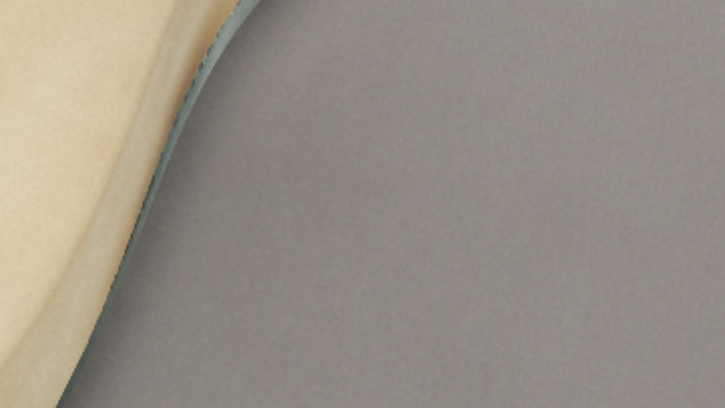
Operator: What's the camera depth reading for the spot at x=131, y=272 (millimeters)?
Robot: The depth is 371mm.
Operator: Work out how far the spot at x=330, y=21 is from the camera's viewpoint. [millimeters]
Robot: Roughly 394mm from the viewpoint.
Operator: Is it more than 180mm from the camera to the spot at x=27, y=382? Return a boolean.
Robot: True
Operator: Estimate the camera's range to the spot at x=525, y=342. [millimeters]
Robot: About 371mm from the camera.
Operator: Kindly provide the distance between the spot at x=440, y=374 and the spot at x=330, y=21. [millimeters]
Robot: It's about 46mm.
Operator: Find the depth of the spot at x=354, y=117. [millimeters]
Robot: 386mm.
Operator: The spot at x=440, y=374 is how far from the camera (millimeters)?
Robot: About 367mm.
